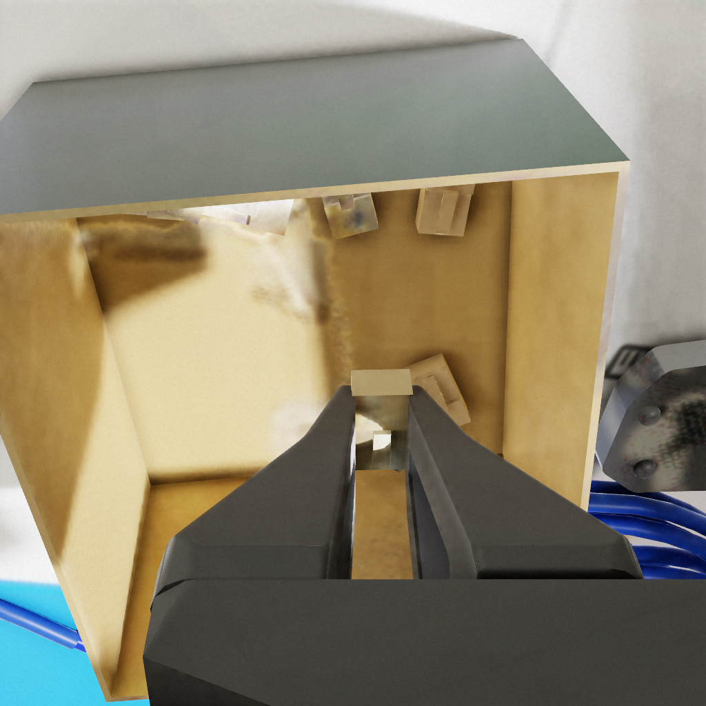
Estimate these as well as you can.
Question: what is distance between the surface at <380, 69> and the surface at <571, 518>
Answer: approx. 11.7 centimeters

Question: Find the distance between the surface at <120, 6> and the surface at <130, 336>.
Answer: approx. 8.7 centimeters

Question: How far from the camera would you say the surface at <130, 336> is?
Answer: approx. 23.5 centimeters

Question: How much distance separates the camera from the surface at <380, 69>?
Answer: approx. 18.5 centimeters

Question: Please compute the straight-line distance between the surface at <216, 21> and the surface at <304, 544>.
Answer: approx. 13.8 centimeters

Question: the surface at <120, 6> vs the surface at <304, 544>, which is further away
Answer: the surface at <120, 6>

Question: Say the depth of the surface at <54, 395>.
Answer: approx. 18.5 centimeters

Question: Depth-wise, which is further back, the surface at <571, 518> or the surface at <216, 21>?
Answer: the surface at <216, 21>

